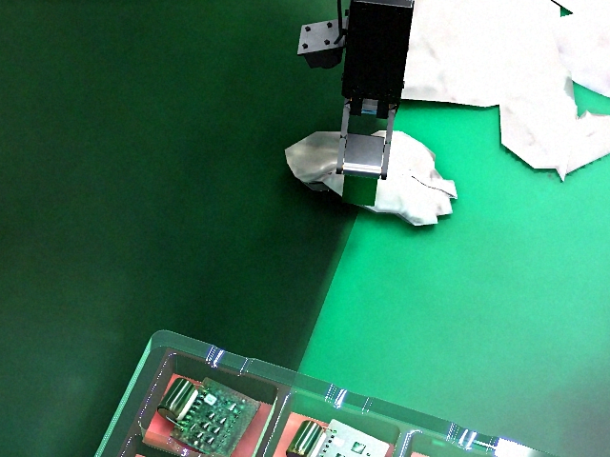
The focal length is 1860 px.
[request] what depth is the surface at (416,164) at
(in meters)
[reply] 1.37
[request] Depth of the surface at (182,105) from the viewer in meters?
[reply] 1.42
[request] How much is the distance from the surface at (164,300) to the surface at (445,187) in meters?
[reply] 0.23
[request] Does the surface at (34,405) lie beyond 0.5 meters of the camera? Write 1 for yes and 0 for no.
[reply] 1
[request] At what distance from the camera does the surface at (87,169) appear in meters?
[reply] 1.38
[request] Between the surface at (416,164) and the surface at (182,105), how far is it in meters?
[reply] 0.19
